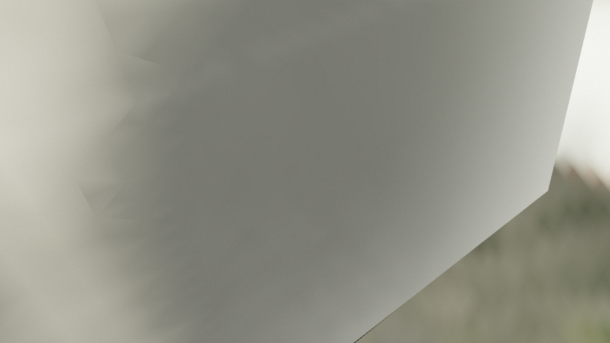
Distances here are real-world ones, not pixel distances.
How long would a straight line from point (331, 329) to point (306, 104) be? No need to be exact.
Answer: roughly 1.5 m
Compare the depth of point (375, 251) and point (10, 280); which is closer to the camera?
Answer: point (10, 280)
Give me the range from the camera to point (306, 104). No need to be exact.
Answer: roughly 1.5 m
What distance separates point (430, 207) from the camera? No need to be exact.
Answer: roughly 2.4 m
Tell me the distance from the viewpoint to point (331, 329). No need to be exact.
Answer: roughly 2.2 m
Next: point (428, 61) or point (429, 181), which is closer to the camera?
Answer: point (428, 61)
